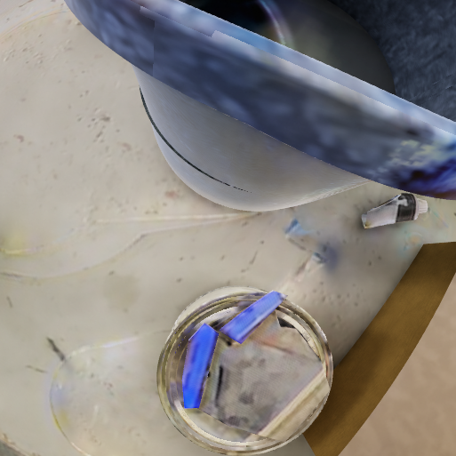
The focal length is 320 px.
Input: I'm curious how wide the blue strip located at (192,388) is. (Unit: inches)
Output: 0.8 inches
Input: Determine whether the blue strip located at (192,388) or the small white container located at (392,209) is closer to the camera.
Output: The blue strip
Input: what is distance of the round tin located at (216,300) to the camera
(Unit: inches)
Output: 10.4 inches
